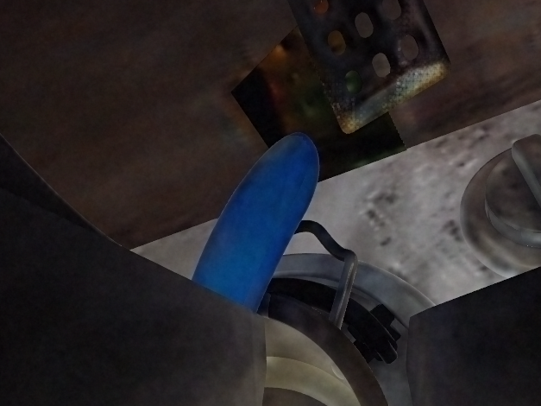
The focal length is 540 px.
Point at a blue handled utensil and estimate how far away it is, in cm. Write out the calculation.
Pixel: (276, 193)
Opposite edges: (230, 198), (295, 230)
Span in the image = √((295 − 230)² + (230 − 198)²) = 72 px
Real span ≈ 1.7 cm
Distance = focal length × real span ÷ span in the image = 540 × 1.7 ÷ 72 = 12.8 cm
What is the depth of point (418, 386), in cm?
8.5
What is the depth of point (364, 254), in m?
0.182
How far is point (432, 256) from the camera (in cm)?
17.0
